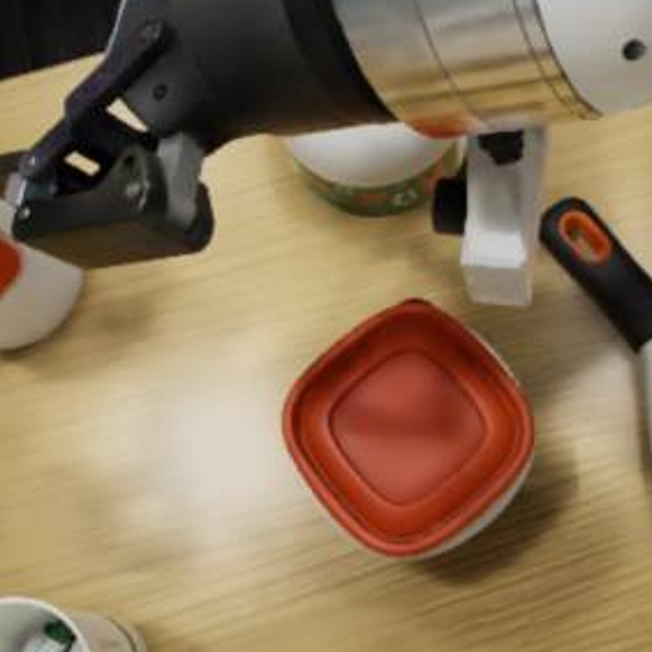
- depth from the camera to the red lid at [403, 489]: 16.9 inches
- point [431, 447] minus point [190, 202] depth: 7.2 inches
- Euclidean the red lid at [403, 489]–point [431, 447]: 1.0 inches
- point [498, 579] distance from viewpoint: 19.1 inches
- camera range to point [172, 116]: 9.8 inches
